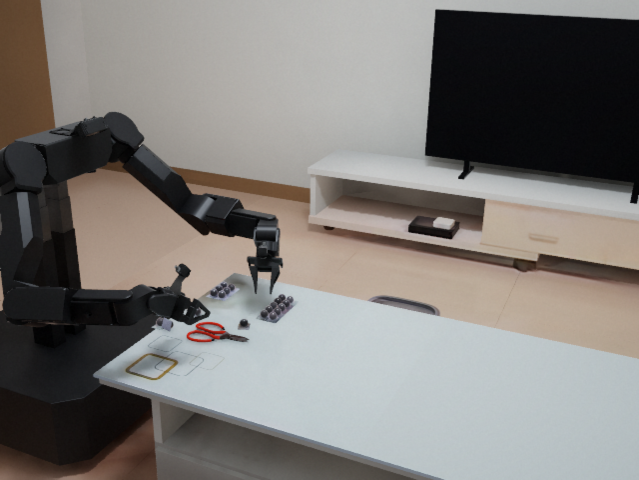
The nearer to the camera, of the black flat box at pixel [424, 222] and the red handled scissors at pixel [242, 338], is the red handled scissors.
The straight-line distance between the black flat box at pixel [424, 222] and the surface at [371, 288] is 0.6 m.
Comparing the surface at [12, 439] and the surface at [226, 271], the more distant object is the surface at [226, 271].
